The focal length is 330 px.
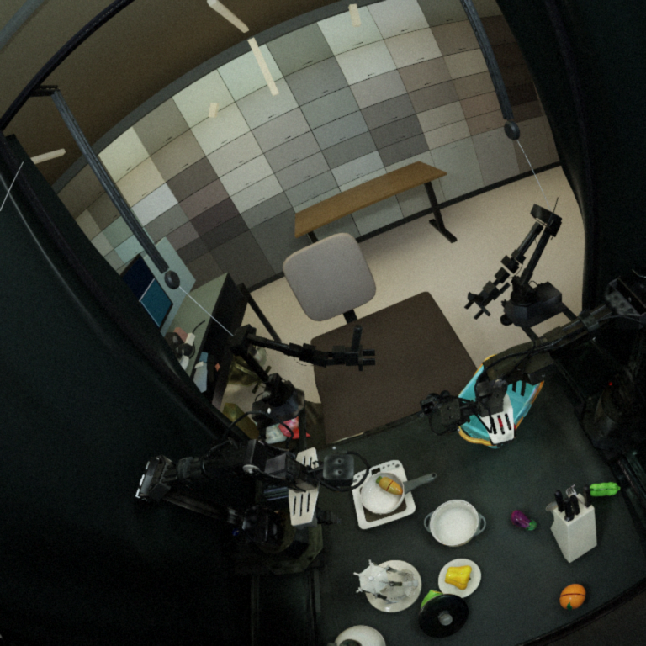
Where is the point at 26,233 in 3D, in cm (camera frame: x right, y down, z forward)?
(-64.2, -19.4, 49.7)

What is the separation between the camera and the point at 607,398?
1.924ft

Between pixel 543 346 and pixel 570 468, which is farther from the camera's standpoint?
pixel 570 468

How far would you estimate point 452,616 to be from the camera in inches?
18.70

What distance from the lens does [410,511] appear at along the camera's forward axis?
0.72 metres

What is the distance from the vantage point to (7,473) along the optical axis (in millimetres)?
319

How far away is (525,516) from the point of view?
576 millimetres

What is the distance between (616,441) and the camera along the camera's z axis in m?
0.55

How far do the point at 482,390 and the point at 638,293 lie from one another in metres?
0.33

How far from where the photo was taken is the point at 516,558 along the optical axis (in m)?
0.53

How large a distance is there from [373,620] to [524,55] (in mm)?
1469

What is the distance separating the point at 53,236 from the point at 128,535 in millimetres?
677

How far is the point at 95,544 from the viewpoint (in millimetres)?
406

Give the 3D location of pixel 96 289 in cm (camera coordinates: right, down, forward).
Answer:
(-53.3, -7.8, 65.3)

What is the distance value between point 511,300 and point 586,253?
0.33m

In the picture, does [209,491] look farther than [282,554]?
Yes

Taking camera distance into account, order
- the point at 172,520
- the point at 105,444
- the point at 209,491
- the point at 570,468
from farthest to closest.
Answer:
1. the point at 209,491
2. the point at 172,520
3. the point at 570,468
4. the point at 105,444
